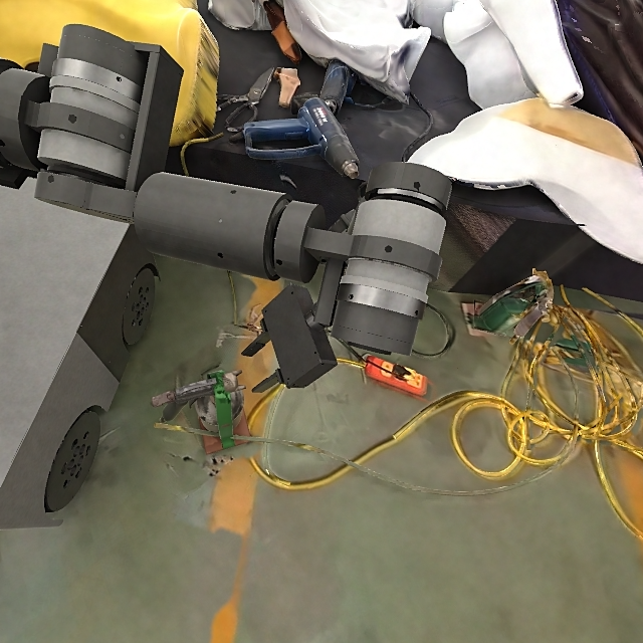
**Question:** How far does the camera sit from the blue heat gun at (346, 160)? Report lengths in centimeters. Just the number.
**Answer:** 82

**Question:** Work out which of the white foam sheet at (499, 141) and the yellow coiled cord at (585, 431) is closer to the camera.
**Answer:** white foam sheet

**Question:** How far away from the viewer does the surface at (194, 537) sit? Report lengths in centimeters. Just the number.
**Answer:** 80

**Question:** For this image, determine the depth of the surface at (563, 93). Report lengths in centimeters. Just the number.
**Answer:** 93

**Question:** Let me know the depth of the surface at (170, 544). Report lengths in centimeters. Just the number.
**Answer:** 78

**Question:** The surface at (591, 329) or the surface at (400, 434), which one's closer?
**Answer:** surface at (400, 434)

